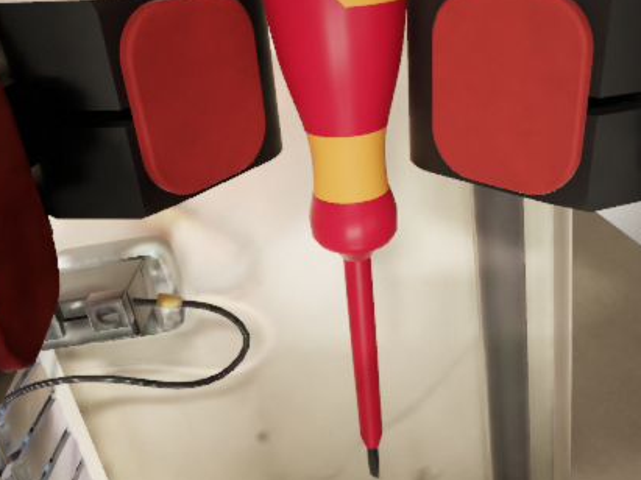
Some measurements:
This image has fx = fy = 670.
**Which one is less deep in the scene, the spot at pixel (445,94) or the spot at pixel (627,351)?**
spot at pixel (445,94)

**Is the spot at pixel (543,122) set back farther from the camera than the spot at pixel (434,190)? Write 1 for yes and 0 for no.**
0

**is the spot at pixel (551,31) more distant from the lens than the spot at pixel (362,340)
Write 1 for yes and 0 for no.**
0

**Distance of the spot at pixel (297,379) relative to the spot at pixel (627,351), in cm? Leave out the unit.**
127.8

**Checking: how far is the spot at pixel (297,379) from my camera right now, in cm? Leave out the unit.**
24.6

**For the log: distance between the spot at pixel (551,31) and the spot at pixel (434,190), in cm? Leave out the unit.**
11.6

